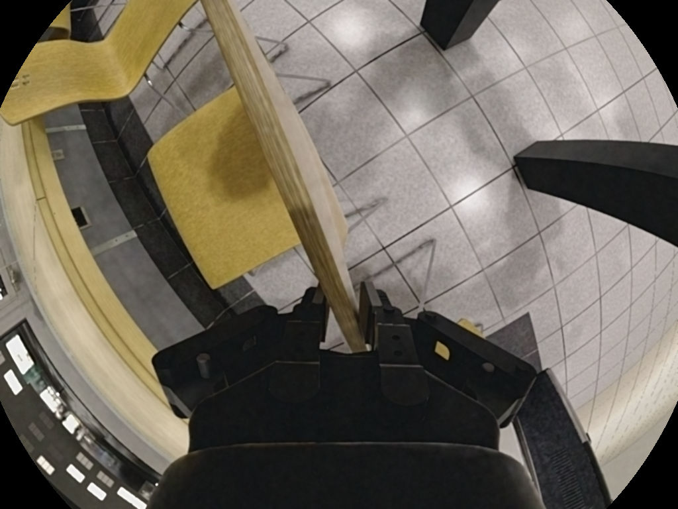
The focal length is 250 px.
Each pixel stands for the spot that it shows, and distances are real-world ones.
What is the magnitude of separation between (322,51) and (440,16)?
43.8 centimetres

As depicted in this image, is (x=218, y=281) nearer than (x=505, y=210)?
Yes

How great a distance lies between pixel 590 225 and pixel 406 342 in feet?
4.293

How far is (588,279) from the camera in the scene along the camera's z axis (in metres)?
0.824

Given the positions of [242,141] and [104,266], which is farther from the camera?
[104,266]

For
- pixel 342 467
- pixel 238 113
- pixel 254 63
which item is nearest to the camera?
pixel 342 467

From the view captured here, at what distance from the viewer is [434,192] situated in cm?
85.0

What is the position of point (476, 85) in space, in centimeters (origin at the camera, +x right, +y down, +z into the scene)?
(49.1, -60.4, 67.5)

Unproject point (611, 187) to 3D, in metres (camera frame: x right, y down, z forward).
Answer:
(0.597, -0.147, 0.311)

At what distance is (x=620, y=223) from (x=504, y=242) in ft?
2.509

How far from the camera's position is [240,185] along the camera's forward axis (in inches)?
19.44

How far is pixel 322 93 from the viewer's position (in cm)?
78.4

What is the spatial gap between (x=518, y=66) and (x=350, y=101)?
0.686m

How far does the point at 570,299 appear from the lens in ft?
2.885

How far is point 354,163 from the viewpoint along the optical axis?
2.823 ft

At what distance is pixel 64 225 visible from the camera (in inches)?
13.40

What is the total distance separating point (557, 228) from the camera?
790 mm
